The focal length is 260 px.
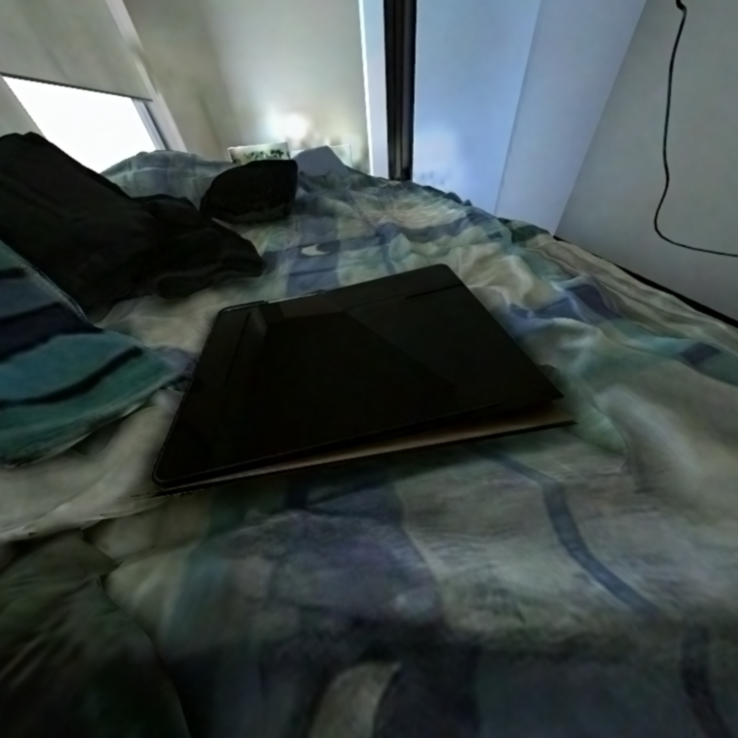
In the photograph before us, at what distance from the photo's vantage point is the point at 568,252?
1.119 feet

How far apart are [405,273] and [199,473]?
0.292m

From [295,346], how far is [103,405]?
0.151 m

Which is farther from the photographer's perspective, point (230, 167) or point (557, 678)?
point (230, 167)

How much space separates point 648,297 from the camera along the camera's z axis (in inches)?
10.31

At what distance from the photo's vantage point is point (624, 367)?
0.188m

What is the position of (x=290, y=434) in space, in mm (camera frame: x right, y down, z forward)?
(-56, 46, 182)

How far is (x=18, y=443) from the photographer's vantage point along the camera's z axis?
0.530 feet

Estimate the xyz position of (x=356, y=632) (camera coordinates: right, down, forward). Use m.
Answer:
(-0.005, 0.109, 0.106)

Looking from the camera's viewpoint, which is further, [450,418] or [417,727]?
[450,418]

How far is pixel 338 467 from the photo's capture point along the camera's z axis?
18.7 cm

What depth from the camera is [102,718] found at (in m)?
0.083

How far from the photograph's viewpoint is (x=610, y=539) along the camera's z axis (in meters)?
0.124

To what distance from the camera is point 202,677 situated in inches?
4.17

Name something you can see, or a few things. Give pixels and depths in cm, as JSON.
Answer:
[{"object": "tablet", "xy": [414, 350], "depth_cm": 23.3}]

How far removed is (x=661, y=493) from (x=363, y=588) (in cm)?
16.9

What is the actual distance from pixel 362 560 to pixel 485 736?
67 millimetres

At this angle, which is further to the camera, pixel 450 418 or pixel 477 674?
pixel 450 418
